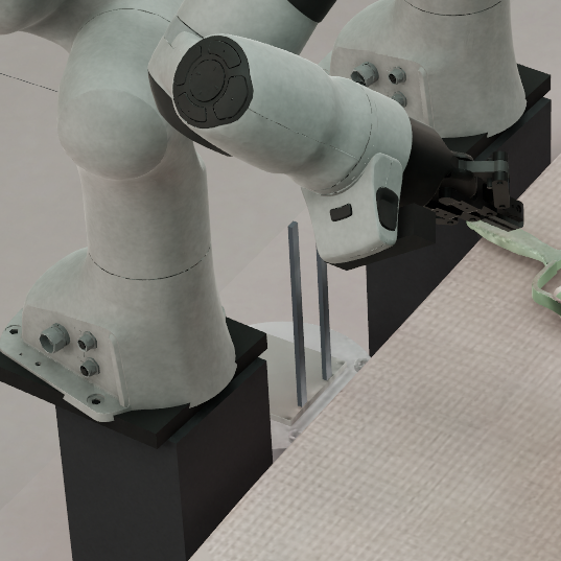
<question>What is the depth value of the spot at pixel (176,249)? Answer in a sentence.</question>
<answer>From the lens, the spot at pixel (176,249) is about 2.95m away.</answer>
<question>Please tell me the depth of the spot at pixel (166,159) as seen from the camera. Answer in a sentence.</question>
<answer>In camera coordinates, the spot at pixel (166,159) has a depth of 2.84m.</answer>
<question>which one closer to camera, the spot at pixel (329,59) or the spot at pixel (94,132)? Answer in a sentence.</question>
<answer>Measured from the camera, the closer of the spot at pixel (329,59) and the spot at pixel (94,132) is the spot at pixel (94,132).</answer>
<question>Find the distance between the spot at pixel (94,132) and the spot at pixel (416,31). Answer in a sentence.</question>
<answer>Measured point to point, the spot at pixel (94,132) and the spot at pixel (416,31) are 0.61m apart.</answer>
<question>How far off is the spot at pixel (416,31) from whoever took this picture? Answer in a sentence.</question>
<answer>The distance from the camera to the spot at pixel (416,31) is 3.31m.</answer>
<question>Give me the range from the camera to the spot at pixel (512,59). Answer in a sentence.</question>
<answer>The distance between the camera and the spot at pixel (512,59) comes out to 3.35m.</answer>
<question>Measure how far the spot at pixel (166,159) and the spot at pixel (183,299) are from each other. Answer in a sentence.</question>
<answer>The vector from the spot at pixel (166,159) to the spot at pixel (183,299) has a length of 0.19m.</answer>
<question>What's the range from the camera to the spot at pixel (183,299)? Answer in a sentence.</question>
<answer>From where the picture was taken, the spot at pixel (183,299) is about 2.99m away.</answer>
